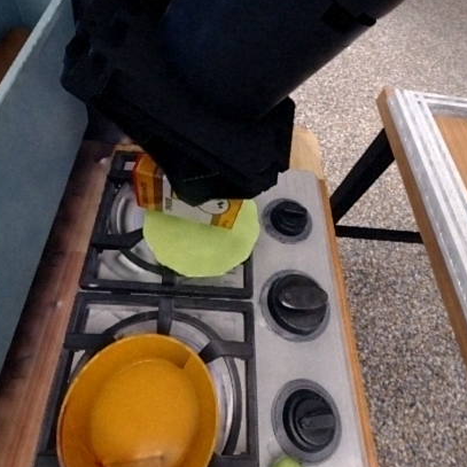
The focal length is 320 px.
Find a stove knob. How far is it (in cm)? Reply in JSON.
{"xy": [289, 223], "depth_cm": 28.4}
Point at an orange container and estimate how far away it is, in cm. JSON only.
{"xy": [161, 403], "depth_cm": 19.6}
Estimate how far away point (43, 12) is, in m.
0.215
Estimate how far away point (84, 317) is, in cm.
23.6
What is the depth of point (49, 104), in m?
0.198
